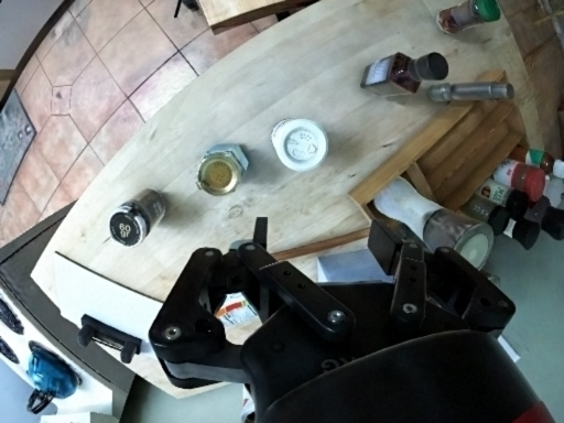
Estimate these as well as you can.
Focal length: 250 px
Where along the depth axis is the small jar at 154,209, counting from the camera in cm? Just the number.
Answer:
31.2
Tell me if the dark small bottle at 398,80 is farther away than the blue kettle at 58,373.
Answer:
No.
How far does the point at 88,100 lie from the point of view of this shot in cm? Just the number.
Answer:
102.9
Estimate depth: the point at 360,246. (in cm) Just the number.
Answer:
40.5
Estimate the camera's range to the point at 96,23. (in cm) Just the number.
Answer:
86.6
